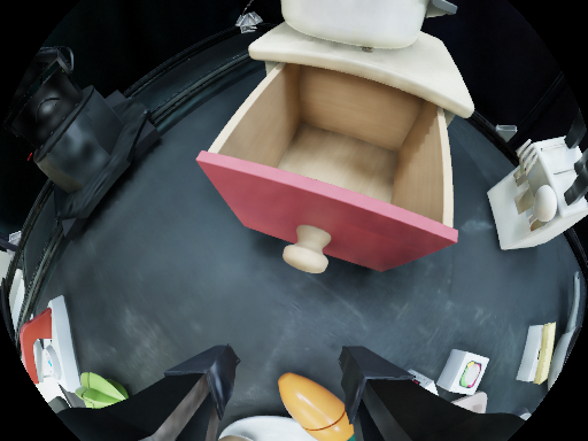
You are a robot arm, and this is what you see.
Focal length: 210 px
Any idea how far pixel x=168, y=419 is from the red-fronted wooden box @ x=354, y=195?
9 cm
Estimate the camera's range to pixel x=463, y=84.
9 cm
If I'm looking through this camera, how far away is the red-fronted wooden box @ x=354, y=195?
7 cm
Who's farther from the camera here, pixel x=268, y=190 or pixel x=511, y=273?
pixel x=511, y=273
From the camera's viewpoint, is pixel x=171, y=45 closer in than pixel x=267, y=97? (Y/N)
N
Please tell me the depth of pixel x=168, y=419 as seen from the camera.
3 cm
